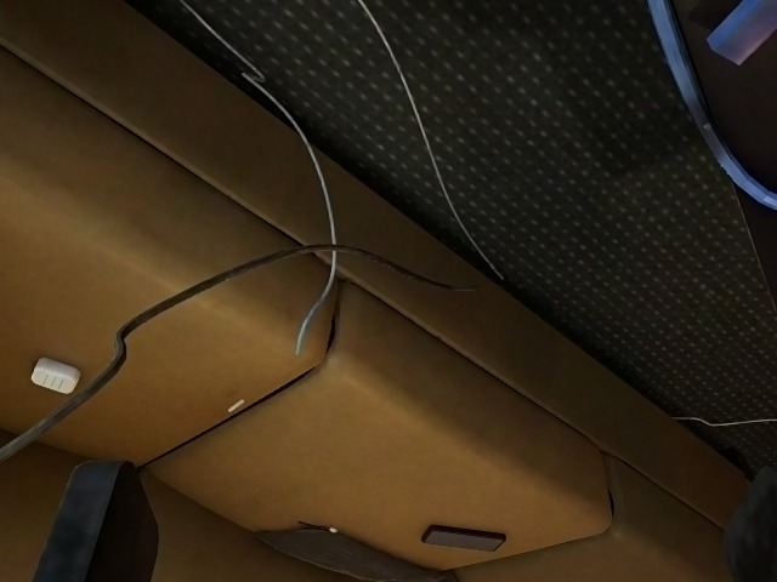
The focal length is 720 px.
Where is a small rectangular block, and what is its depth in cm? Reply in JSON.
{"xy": [464, 541], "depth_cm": 112.5}
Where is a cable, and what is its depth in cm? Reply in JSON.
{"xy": [676, 55], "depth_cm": 24.0}
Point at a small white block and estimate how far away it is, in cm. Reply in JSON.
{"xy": [57, 378], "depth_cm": 85.6}
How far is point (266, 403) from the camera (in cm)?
94.7
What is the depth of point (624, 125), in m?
1.096
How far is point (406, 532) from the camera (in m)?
1.137
